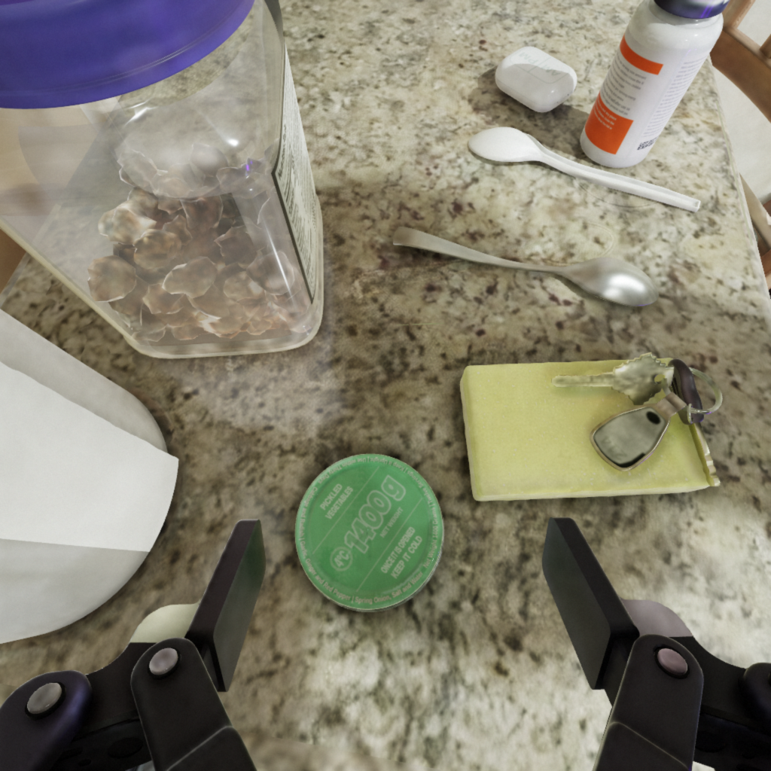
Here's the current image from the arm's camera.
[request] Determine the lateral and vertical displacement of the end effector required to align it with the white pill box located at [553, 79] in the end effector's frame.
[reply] 12.1 centimeters to the right, then 17.8 centimeters up
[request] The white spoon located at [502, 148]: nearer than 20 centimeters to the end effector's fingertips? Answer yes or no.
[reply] no
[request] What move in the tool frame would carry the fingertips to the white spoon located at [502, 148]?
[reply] 7.9 centimeters to the right, then 12.8 centimeters up, then 24.2 centimeters forward
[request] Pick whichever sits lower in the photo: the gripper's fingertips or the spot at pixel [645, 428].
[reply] the gripper's fingertips
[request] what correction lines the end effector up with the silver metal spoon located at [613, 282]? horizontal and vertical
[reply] 13.1 centimeters to the right, then 4.8 centimeters up
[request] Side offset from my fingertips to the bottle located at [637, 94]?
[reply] 15.2 centimeters to the right
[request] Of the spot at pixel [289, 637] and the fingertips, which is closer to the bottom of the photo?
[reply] the spot at pixel [289, 637]
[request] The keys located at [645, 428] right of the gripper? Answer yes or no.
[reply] yes
